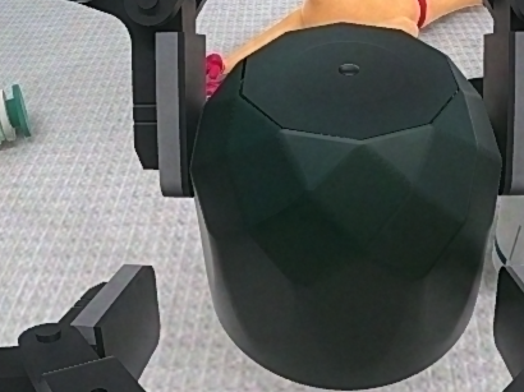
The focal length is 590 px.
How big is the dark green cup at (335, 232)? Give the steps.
Physical span ≈ 8.6 cm
Endpoints: (314, 386), (365, 25)
Span in pixels = √((365 - 314)² + (386 - 25)²) = 365 px
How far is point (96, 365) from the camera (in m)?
0.079
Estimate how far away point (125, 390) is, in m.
0.074
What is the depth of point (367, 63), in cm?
12.6
